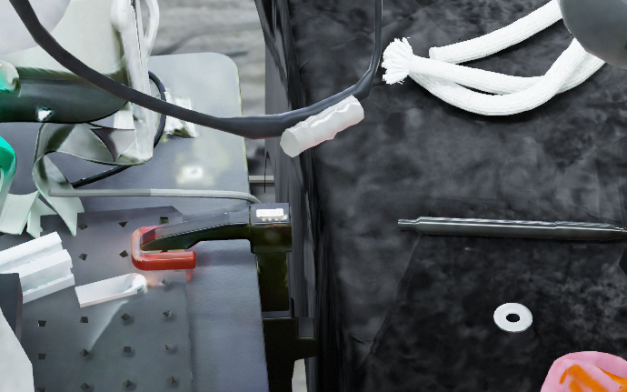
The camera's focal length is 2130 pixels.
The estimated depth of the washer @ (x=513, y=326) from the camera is 1.24 m.
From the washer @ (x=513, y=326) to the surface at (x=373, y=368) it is 0.09 m.
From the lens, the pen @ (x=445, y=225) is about 1.28 m away.
